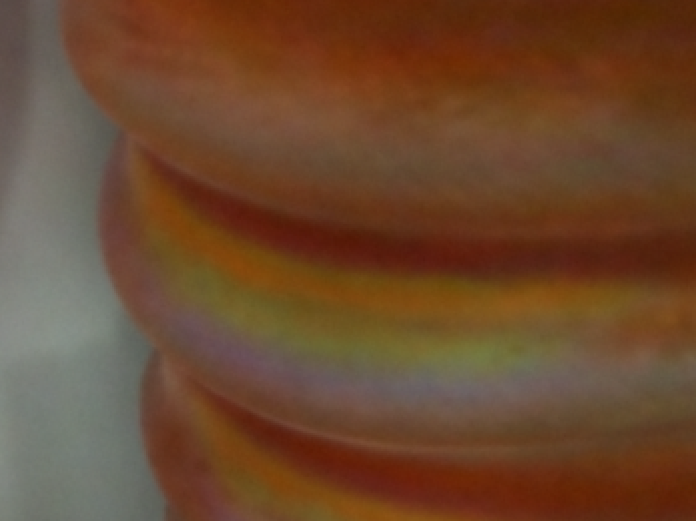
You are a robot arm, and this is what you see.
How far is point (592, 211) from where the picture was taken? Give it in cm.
6.6 cm

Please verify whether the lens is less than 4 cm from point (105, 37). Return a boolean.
false

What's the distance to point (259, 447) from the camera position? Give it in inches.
3.4 in

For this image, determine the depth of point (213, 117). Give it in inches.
2.7 in

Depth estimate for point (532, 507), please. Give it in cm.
7.9 cm

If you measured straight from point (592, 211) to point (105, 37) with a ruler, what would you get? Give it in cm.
3.1 cm

